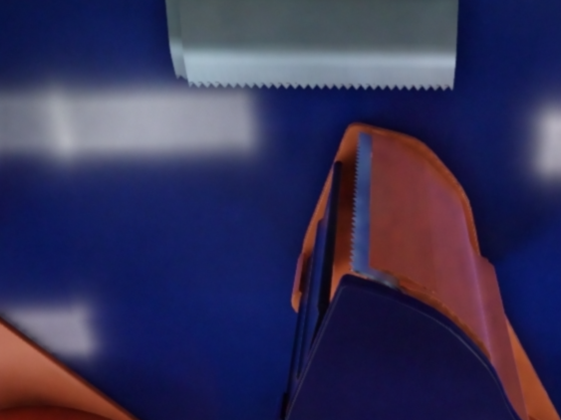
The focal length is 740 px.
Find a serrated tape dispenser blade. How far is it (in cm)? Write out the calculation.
Pixel: (335, 47)
Opposite edges: (181, 34), (456, 37)
Size in the image = √((456 - 181)² + (37 - 34)²) = 275 px
Actual size ≈ 5.4 cm
Distance = focal length × actual size / size in the image = 740 × 5.4 / 275 = 14.5 cm
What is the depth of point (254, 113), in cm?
16.2
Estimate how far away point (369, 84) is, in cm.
15.3
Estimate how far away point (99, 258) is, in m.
0.18
